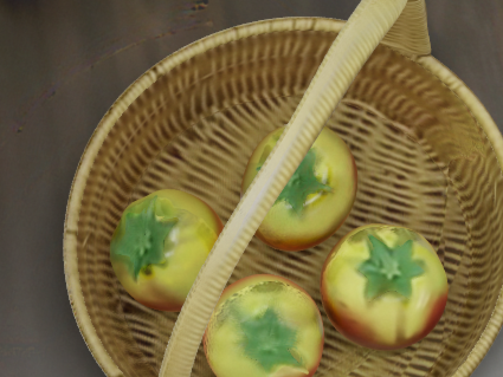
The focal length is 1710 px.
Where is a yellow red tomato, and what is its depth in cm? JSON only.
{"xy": [392, 283], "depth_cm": 94.8}
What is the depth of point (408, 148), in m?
1.021
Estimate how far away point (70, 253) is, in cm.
93.0
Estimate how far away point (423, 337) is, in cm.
97.1
